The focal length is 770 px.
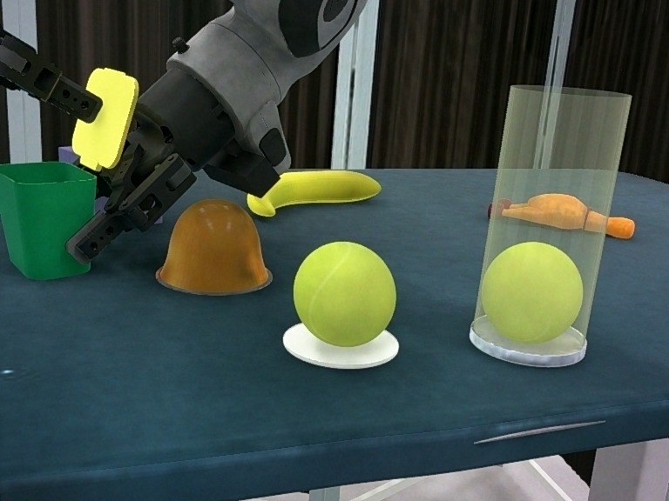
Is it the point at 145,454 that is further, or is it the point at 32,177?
the point at 32,177

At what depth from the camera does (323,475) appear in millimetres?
378

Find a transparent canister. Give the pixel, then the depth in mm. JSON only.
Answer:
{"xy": [528, 225], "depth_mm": 461}

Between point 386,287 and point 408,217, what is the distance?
15.13 inches

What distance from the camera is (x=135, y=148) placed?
0.598 m

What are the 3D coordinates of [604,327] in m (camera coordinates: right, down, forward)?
(0.191, 0.055, 0.548)

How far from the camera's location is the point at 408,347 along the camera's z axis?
19.31 inches

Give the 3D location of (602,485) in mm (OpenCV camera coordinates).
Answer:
(341, 300, 985)

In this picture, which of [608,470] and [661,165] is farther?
[661,165]

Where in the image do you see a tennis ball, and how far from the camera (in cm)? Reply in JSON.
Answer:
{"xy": [353, 303], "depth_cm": 44.4}

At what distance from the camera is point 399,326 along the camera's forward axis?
524mm

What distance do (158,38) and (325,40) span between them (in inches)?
27.66

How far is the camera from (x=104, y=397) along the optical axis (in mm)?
402

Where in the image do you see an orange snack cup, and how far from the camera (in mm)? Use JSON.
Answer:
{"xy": [227, 238], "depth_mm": 565}

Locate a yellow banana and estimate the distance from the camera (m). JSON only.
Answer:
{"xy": [320, 186], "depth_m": 0.851}

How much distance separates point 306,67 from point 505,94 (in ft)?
2.863

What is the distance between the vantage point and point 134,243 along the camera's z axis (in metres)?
0.671

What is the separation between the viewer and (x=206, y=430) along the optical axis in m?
0.376

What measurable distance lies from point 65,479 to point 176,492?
49mm

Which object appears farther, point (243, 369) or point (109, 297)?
point (109, 297)

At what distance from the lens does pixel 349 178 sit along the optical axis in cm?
86.7

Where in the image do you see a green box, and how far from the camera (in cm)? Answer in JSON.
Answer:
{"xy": [40, 210], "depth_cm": 54.5}
